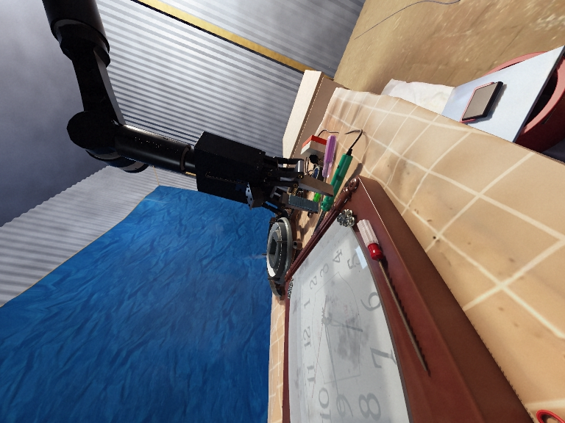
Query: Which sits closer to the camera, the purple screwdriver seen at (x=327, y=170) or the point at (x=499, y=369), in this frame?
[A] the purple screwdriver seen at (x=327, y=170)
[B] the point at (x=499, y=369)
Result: B
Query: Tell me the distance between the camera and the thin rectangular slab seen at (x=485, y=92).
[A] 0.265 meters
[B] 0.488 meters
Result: B
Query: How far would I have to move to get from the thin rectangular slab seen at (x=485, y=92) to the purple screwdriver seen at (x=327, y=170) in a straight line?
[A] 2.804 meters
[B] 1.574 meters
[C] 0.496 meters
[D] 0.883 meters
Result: C
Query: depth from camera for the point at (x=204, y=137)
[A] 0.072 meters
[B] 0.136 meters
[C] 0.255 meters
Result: C
